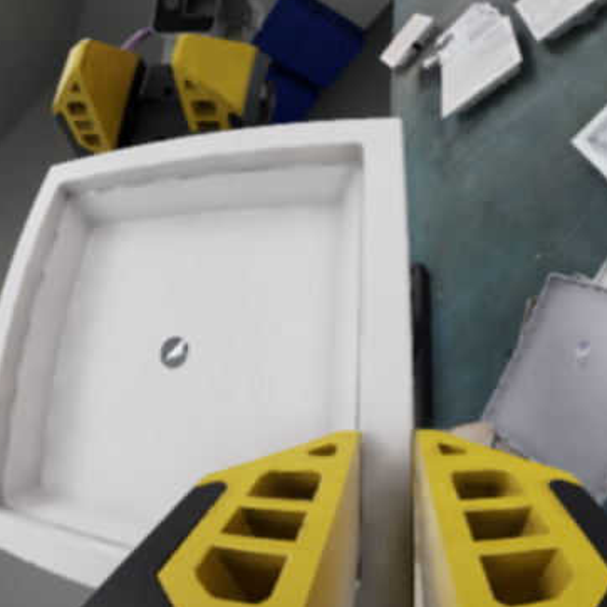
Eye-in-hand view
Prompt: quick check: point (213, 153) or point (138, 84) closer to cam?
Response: point (213, 153)

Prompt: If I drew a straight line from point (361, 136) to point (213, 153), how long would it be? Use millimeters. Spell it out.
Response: forty-nine millimetres

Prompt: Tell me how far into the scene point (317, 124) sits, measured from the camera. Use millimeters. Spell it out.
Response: one hundred thirty millimetres

